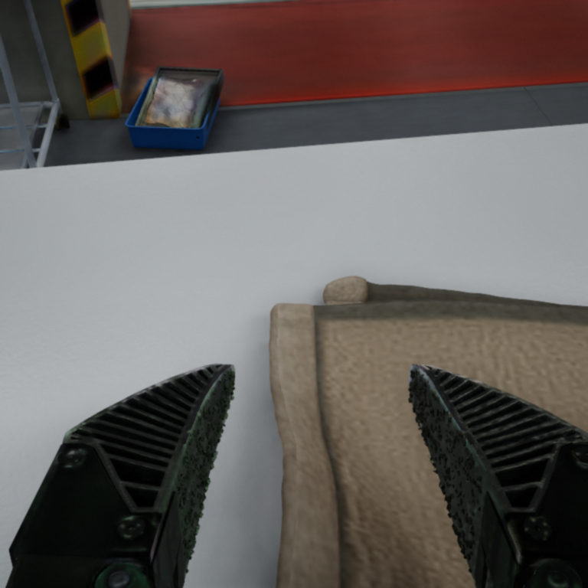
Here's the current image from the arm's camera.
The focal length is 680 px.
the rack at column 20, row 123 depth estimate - 152.3 centimeters
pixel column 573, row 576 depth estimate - 11.1 centimeters
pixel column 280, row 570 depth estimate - 16.0 centimeters
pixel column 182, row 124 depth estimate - 182.5 centimeters
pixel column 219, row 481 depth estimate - 21.6 centimeters
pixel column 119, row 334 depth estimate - 26.1 centimeters
